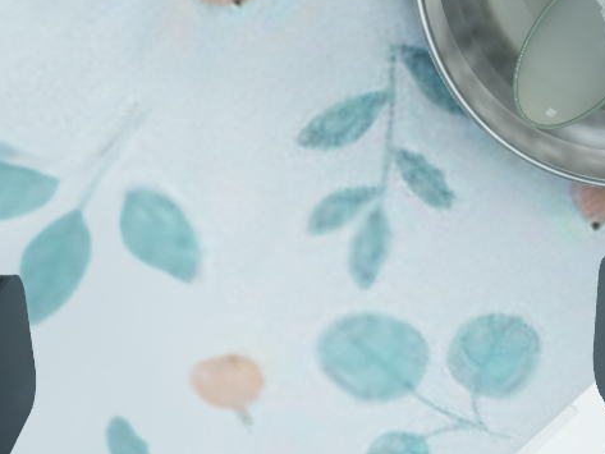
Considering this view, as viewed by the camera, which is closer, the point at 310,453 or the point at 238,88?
the point at 238,88

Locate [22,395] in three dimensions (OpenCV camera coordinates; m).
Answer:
(-0.041, 0.025, 0.145)

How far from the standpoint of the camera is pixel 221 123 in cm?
27.2

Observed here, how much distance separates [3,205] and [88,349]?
0.168ft

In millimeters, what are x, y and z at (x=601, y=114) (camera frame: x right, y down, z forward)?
(84, -32, 278)

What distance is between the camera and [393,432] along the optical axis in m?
0.32

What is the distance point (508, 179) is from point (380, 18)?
6.1 centimetres

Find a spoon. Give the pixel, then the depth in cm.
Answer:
(567, 45), 26.7 cm

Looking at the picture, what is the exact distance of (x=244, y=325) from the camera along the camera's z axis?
29.8cm

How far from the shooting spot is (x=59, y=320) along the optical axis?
0.961 ft

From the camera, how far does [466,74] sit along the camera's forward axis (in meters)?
0.26

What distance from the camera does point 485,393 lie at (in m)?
0.31

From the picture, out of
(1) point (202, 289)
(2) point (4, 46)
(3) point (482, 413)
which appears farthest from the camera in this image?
(3) point (482, 413)

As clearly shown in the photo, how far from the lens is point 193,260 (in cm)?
28.8

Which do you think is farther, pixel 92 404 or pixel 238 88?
pixel 92 404

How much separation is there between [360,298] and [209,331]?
46 mm

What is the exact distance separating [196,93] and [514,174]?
0.09 meters

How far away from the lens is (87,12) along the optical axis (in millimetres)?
258
